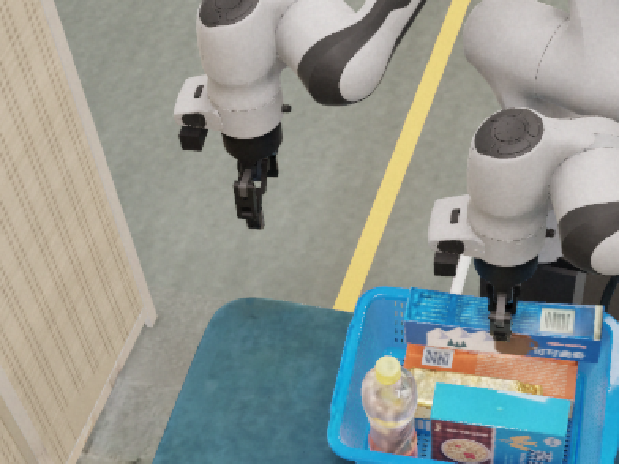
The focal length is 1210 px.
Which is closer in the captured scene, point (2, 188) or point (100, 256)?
point (2, 188)

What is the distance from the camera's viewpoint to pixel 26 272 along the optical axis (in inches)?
82.98

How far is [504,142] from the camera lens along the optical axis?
126.7 centimetres

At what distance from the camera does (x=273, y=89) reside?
56.24 inches

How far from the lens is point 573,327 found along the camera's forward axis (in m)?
1.507

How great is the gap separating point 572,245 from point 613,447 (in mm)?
348

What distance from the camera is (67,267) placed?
88.86 inches

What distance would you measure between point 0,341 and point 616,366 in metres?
1.055

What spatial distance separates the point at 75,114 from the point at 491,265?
1030 mm

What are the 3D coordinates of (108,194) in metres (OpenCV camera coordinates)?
(-0.393, -0.073, 2.363)

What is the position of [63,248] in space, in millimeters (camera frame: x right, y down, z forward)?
(-455, 30, 2230)

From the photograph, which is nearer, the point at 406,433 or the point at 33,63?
the point at 406,433

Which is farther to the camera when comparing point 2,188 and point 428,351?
point 2,188

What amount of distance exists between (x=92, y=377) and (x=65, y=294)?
26.1 cm

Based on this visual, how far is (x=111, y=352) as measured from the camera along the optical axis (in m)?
2.526

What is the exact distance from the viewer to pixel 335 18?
4.459 feet

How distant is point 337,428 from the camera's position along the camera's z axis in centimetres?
152.9
